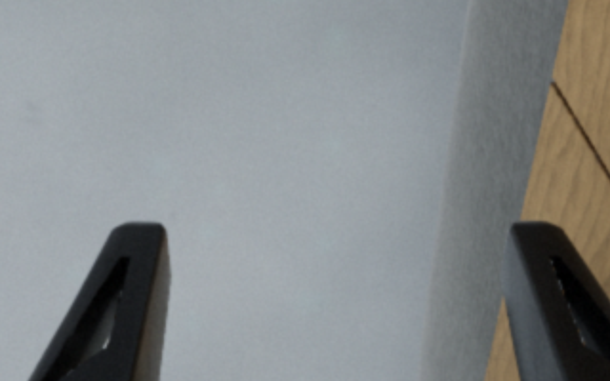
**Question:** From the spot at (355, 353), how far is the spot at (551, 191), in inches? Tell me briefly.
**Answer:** Straight line: 24.2 in.

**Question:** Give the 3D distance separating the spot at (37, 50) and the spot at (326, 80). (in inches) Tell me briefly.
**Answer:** Around 7.6 in, point to point.

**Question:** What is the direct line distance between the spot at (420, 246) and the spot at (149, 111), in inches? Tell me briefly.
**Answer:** About 10.1 in, straight-line.

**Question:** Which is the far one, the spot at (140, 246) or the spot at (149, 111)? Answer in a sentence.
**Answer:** The spot at (149, 111), it's more distant.

